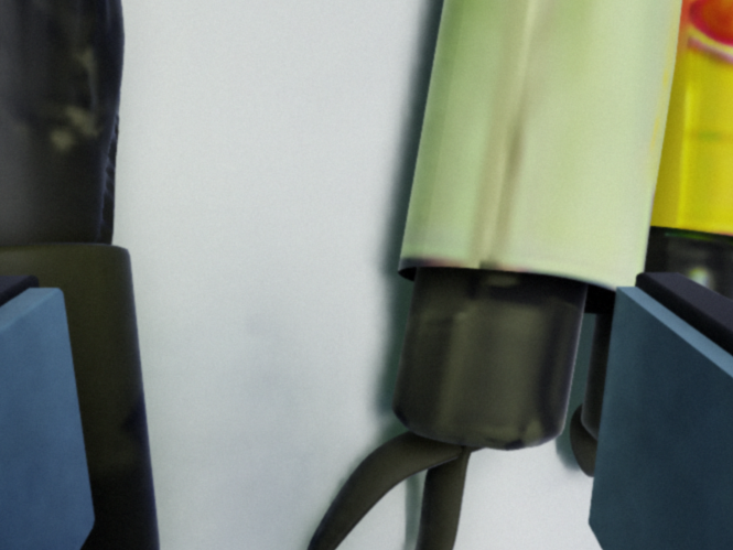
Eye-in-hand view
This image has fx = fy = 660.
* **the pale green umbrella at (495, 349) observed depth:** 0.138 metres
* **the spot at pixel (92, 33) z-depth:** 0.104 metres
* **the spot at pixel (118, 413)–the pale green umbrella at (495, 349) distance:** 0.074 metres
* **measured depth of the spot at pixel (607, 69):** 0.137 metres
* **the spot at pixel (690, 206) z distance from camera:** 0.163 metres
